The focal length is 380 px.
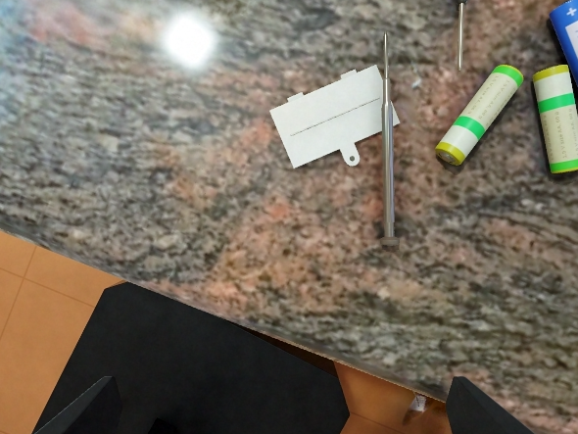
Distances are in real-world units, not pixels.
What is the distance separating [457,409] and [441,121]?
5.29 inches

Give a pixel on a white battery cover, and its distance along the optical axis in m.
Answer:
[358, 114], 0.188 m

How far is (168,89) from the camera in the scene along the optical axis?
7.42 inches

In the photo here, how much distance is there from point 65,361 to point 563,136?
1269mm

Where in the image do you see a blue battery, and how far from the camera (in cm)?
(576,17), 17.6 cm

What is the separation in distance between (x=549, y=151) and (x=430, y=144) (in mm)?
56

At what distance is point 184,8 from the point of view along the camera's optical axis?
0.613 ft

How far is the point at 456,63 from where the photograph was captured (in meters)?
0.19

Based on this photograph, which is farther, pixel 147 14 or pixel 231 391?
pixel 231 391

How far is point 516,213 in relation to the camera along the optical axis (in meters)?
0.19

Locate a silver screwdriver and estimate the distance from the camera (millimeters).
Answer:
[388, 119], 183 millimeters

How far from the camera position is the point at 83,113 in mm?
188

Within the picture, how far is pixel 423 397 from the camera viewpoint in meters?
1.09

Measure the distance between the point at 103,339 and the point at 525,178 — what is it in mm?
866

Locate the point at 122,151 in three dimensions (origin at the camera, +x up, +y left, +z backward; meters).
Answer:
(0.033, 0.084, -0.189)

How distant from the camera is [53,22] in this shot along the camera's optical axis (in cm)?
18.6

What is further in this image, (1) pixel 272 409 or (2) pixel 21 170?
(1) pixel 272 409

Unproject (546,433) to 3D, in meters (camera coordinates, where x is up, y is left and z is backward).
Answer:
(-0.114, -0.135, -0.201)

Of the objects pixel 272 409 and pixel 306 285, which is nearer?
pixel 306 285

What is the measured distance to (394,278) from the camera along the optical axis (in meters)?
0.19
